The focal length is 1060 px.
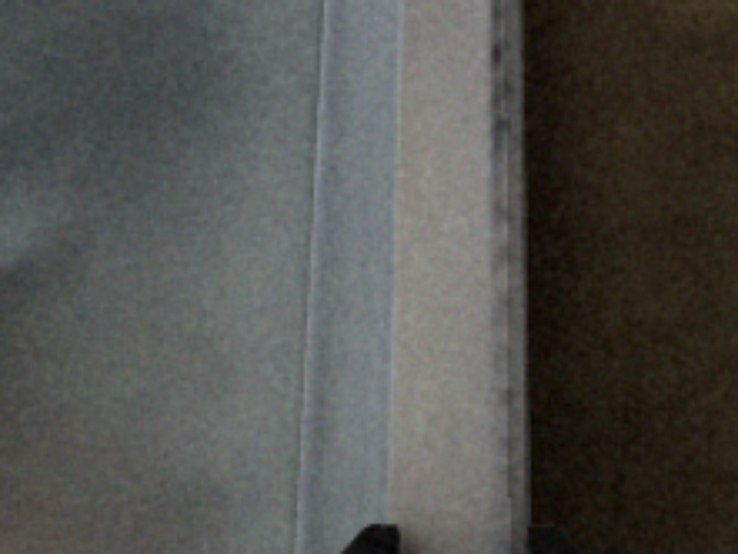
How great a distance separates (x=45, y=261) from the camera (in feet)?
0.421

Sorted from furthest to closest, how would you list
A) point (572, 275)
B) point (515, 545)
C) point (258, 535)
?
point (572, 275), point (258, 535), point (515, 545)

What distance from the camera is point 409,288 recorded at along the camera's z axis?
0.332ft

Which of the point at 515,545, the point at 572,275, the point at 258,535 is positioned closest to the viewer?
the point at 515,545

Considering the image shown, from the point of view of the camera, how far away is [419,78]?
10.9cm

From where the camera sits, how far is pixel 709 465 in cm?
15.1

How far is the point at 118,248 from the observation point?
12.8cm

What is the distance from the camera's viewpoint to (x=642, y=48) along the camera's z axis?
0.177 meters

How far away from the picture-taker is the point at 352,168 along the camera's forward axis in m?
0.125

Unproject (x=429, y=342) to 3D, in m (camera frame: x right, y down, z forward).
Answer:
(0.006, 0.006, 0.099)

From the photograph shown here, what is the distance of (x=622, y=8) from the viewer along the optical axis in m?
0.180

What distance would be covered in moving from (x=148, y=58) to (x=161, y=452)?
0.162 ft

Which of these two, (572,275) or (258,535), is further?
(572,275)

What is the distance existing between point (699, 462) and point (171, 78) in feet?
0.297

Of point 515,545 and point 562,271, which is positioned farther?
point 562,271

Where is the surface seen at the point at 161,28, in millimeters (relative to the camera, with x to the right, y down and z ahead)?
(-26, -31, 137)

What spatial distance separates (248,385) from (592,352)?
61 millimetres

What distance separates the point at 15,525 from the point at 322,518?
0.109 ft

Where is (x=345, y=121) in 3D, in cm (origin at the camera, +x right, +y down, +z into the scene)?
(-0.3, -1.9, 12.9)

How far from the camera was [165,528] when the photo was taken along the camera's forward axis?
0.117m

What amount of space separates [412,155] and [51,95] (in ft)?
0.174

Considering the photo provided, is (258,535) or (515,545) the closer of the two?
(515,545)
